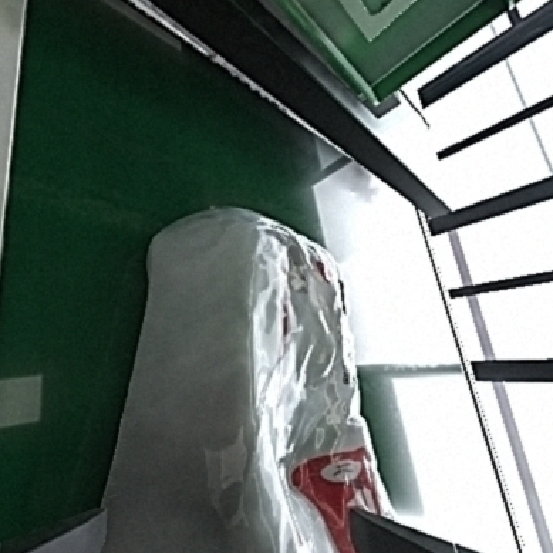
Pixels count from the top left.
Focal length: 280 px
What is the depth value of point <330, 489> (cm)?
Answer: It's about 17.8 cm away.
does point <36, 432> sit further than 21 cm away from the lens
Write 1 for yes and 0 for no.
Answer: 0
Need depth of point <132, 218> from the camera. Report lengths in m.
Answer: I'd estimate 0.195 m.
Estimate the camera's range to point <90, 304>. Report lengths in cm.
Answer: About 15.6 cm from the camera.
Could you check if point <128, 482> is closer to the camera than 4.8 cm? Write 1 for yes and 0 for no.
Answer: 0
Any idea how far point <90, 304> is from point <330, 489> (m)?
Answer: The distance is about 0.189 m.
